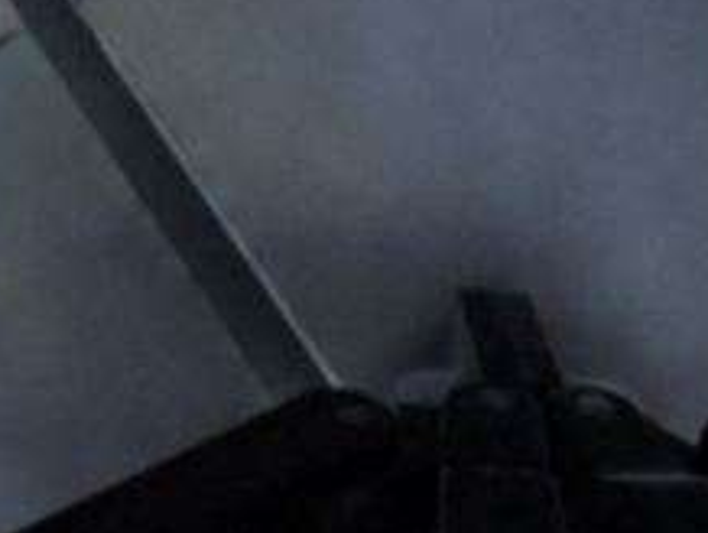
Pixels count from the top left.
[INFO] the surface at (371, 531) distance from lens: 12.0 cm
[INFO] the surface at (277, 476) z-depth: 10.7 cm
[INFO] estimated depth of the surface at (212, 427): 16.7 cm
